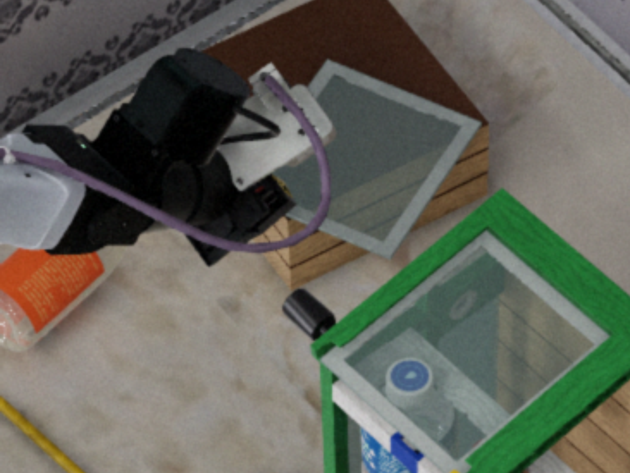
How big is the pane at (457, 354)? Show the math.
True size ≈ 14.0 cm
Edge pixels: (387, 421), (540, 276)
Size in pixels = √((540 - 387)² + (421 - 276)²) = 211 px
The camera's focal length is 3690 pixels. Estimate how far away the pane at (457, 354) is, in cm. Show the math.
Depth = focal length · true size / size in pixels = 3690 · 14.0 / 211 = 244.8 cm
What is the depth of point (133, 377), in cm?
263.8
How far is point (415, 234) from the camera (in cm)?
272.3
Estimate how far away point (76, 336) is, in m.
2.66
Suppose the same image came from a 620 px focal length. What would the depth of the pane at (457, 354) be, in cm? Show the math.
Depth = focal length · true size / size in pixels = 620 · 14.0 / 211 = 41.1 cm
